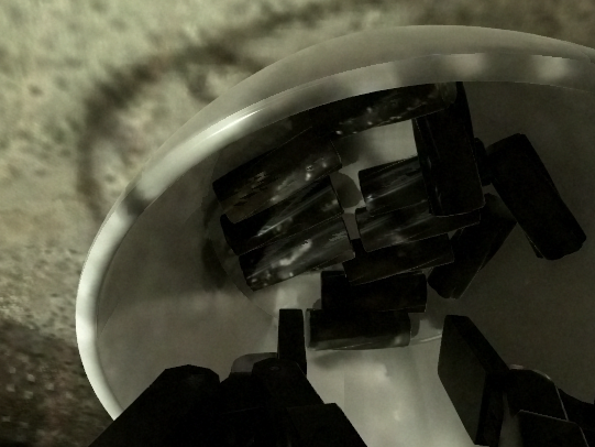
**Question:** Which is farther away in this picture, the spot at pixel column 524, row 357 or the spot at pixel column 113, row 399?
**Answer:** The spot at pixel column 524, row 357

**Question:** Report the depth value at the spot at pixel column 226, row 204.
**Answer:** 15.3 cm

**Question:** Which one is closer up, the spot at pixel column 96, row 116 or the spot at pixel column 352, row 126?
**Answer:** The spot at pixel column 352, row 126

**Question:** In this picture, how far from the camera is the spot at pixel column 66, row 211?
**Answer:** 18.9 cm

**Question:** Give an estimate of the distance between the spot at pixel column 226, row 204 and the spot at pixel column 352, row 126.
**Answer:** 4.3 cm

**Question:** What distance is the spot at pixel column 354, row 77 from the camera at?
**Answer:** 7.5 cm

